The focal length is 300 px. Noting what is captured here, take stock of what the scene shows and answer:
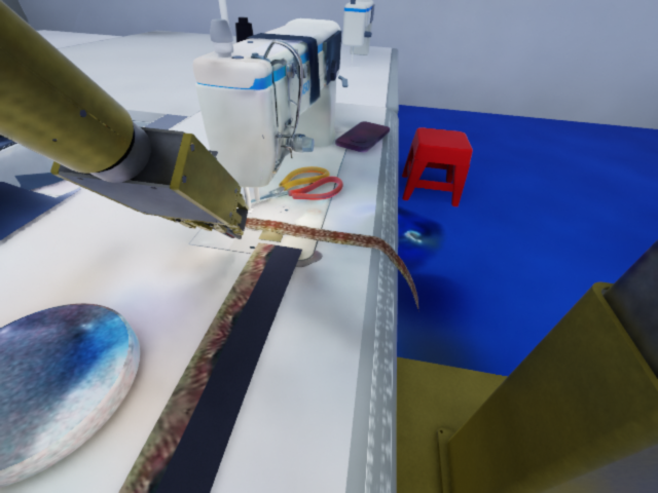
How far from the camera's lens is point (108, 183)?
203 mm

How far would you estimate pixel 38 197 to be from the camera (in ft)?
1.572

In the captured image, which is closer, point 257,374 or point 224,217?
point 224,217

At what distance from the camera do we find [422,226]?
172.7 centimetres

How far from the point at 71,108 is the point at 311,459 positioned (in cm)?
27.4

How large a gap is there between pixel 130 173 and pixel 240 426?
0.704ft

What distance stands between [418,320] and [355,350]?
3.304 feet

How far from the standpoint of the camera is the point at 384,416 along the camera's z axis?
10.84 inches

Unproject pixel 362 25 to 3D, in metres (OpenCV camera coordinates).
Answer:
(0.137, -0.907, 1.236)

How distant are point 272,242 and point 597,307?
38.0cm

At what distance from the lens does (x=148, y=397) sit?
268mm

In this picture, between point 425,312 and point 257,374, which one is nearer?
point 257,374

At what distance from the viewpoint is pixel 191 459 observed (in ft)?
0.767

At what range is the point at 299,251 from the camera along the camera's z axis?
41.8 cm

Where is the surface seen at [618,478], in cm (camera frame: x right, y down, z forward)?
(28.8, 23.0, 30.0)

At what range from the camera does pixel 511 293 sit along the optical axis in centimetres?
137.3

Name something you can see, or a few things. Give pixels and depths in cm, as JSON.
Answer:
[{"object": "brown woven strap", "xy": [261, 224], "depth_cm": 46.0}, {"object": "maroon case", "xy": [359, 135], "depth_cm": 72.2}]

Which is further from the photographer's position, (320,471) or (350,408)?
(350,408)
